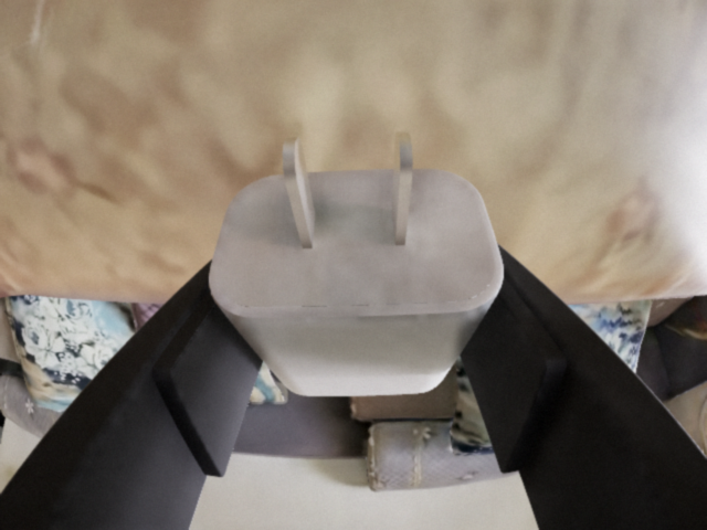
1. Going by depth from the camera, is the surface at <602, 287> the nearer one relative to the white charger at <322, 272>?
No
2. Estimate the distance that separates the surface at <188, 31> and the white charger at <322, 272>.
Around 5.5 inches
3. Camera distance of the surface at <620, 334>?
Around 35.4 inches
